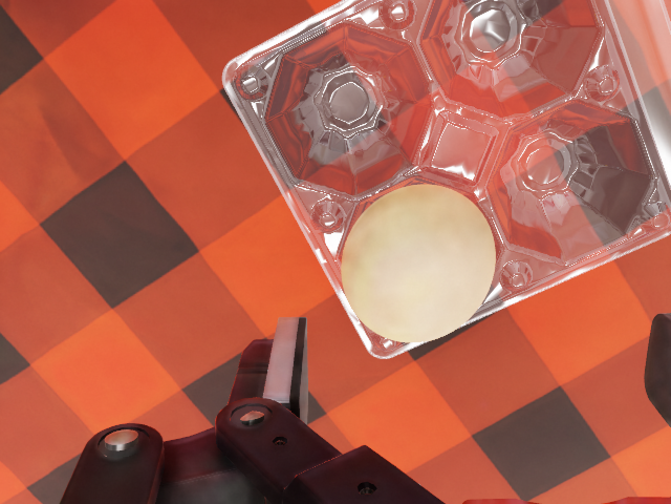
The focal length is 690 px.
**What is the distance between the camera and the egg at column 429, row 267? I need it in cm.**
18.0 centimeters

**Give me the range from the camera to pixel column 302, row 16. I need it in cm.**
22.0 centimeters

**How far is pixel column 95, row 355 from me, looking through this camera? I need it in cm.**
26.2 centimeters

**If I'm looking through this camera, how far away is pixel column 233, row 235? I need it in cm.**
24.6 centimeters

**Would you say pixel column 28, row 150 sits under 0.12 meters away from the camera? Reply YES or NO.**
NO

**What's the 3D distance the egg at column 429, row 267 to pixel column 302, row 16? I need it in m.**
0.095 meters

